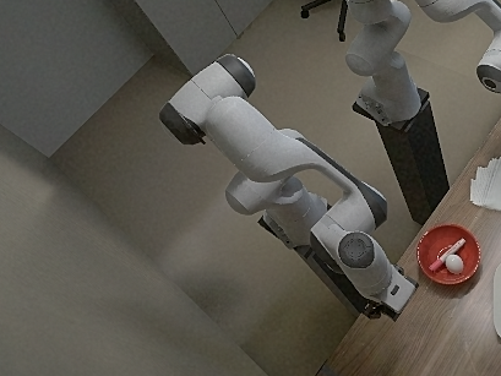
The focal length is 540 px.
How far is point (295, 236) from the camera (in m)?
1.574
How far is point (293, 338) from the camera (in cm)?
235.7
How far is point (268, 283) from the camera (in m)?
2.537
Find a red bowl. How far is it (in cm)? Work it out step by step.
Location: (447, 234)
Edge pixels: (416, 254), (480, 254)
Span in the image = 480 - 416 = 64 px
Actual span: about 16.6 cm
Distance = focal length * actual span / span in the image = 540 * 16.6 / 64 = 140.1 cm
